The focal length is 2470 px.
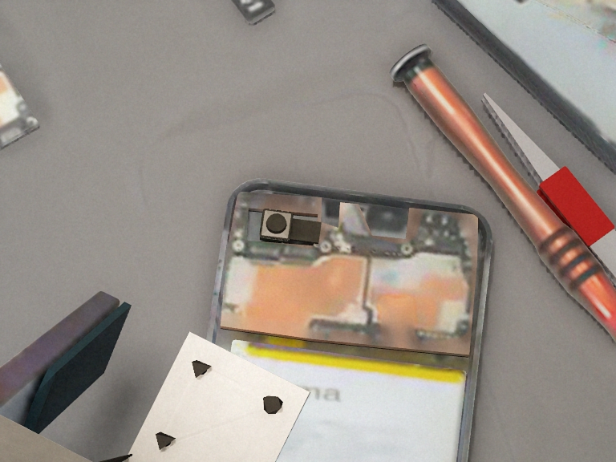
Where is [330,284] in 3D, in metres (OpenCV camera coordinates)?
(0.006, 0.014, 0.667)

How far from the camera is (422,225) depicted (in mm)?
673

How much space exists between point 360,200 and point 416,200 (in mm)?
15

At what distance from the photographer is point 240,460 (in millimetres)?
490

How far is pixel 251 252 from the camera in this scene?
0.669m

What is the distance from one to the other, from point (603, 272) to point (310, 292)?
79mm

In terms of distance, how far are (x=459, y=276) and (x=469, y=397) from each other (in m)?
0.034

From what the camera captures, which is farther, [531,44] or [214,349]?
[531,44]

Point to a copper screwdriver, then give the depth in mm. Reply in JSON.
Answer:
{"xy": [547, 231], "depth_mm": 670}

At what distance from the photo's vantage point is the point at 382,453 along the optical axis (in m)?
0.650

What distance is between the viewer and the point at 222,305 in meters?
0.664

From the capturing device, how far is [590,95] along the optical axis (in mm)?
692

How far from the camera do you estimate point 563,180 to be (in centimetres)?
67.7

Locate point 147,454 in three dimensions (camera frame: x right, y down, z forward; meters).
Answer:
(-0.032, 0.044, 0.492)

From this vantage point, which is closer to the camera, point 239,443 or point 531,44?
point 239,443

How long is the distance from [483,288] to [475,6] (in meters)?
0.086

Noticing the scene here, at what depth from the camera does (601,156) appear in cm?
68.5

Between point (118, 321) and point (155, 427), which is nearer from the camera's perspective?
point (155, 427)
